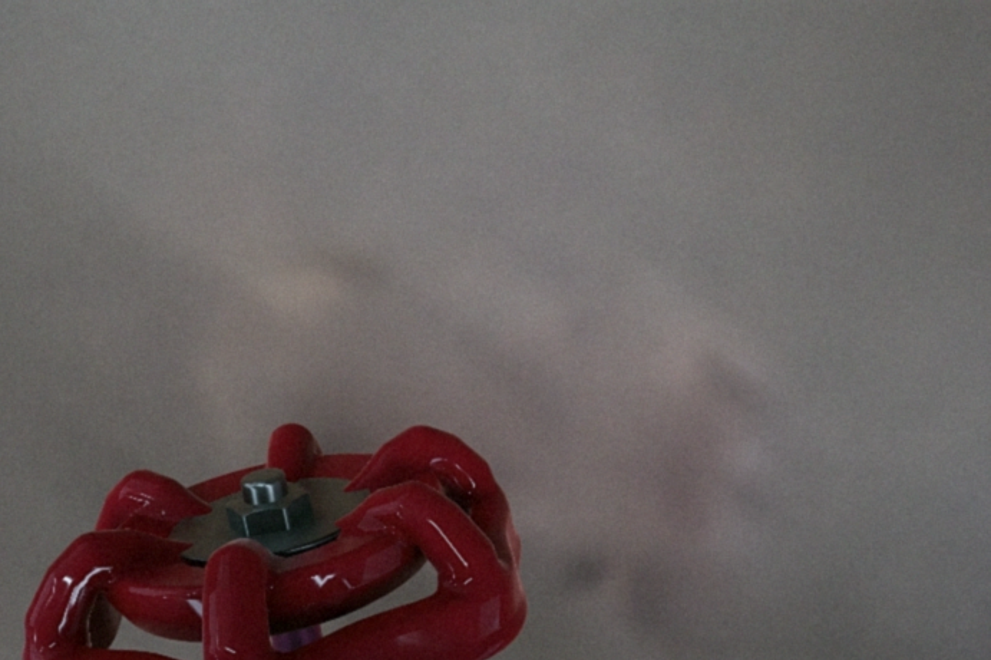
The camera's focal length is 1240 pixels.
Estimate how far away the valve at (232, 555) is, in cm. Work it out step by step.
Actual size ≈ 4.5 cm
Edges: (58, 555), (520, 555)
Apparent size = 520 − 58 = 462 px
Depth = focal length × actual size ÷ apparent size = 1240 × 4.5 ÷ 462 = 12.1 cm
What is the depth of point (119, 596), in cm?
12.1
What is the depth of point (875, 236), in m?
0.208
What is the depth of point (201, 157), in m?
0.211
